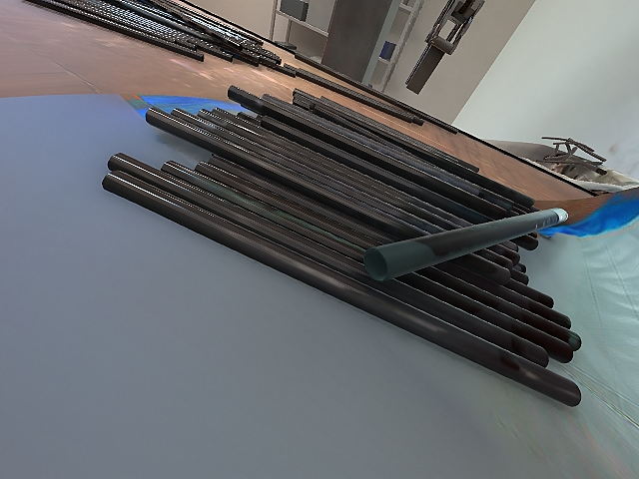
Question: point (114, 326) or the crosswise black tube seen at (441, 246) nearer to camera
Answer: Point (114, 326)

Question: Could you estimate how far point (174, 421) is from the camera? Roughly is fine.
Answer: 6 cm

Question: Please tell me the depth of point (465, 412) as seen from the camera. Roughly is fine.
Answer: 9 cm

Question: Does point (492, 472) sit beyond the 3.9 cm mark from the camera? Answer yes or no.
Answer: Yes

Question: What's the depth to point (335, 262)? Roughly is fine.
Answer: 11 cm

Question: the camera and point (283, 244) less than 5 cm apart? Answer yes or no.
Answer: No

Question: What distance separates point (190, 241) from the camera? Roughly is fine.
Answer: 10 cm

